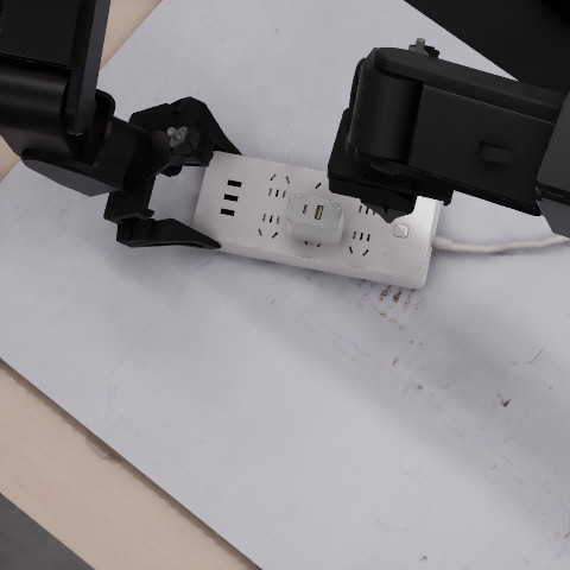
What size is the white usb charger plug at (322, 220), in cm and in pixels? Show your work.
True size ≈ 5.3 cm
Edges: (286, 212), (343, 226)
Apparent size = √((343 − 286)² + (226 − 212)²) = 59 px
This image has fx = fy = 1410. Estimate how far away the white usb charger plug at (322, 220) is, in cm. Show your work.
Depth = focal length × true size / apparent size = 1410 × 5.3 / 59 = 126.7 cm
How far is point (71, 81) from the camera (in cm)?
110.0
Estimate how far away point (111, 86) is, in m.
1.335
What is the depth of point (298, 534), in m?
1.222
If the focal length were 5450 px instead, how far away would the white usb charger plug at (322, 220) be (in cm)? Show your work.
Depth = focal length × true size / apparent size = 5450 × 5.3 / 59 = 489.6 cm
